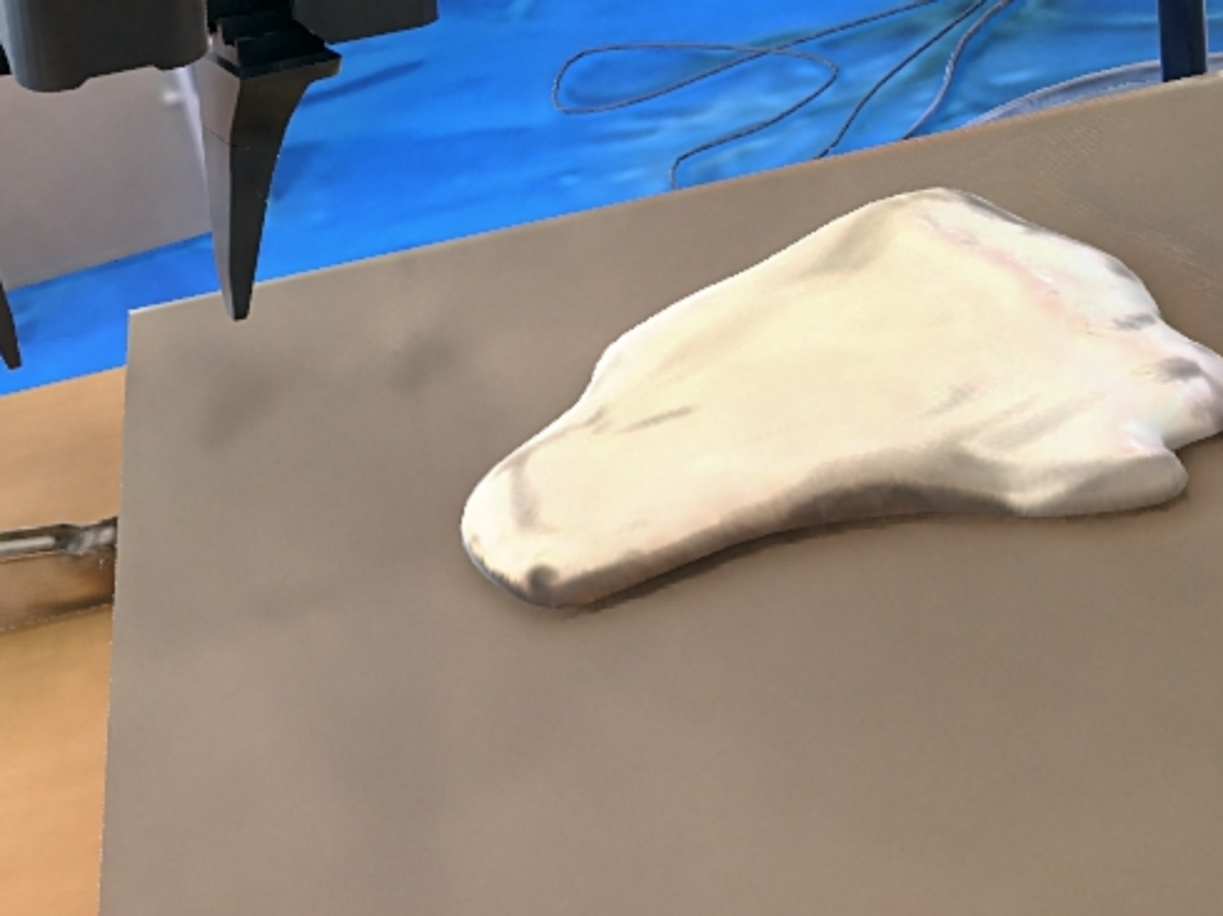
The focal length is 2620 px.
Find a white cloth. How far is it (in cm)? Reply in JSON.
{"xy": [797, 345], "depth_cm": 72.7}
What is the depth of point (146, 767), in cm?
67.4
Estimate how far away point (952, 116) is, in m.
2.10
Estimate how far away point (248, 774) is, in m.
0.66
